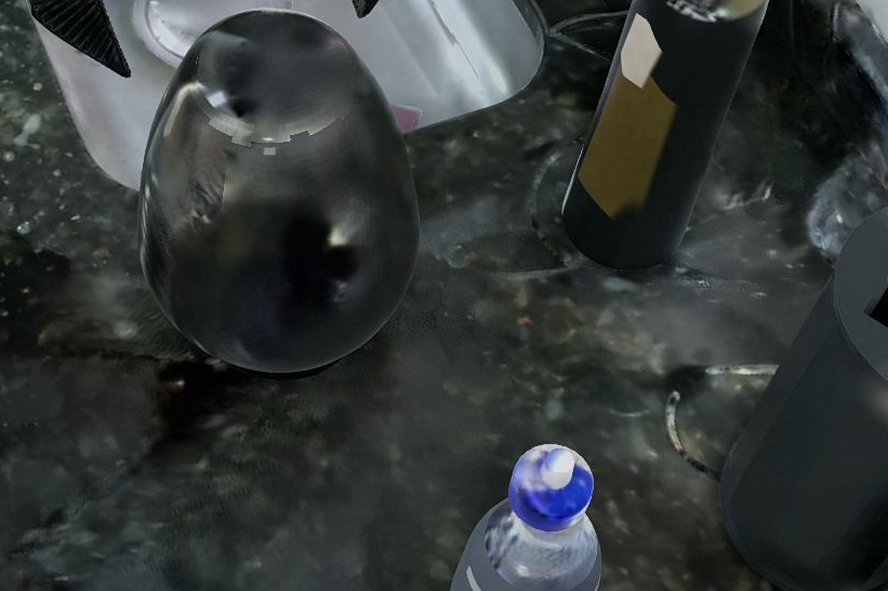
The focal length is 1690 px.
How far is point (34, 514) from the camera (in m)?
0.83
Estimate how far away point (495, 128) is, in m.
0.97
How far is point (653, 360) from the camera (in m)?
0.89
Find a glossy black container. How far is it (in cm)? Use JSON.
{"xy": [241, 182], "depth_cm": 72.8}
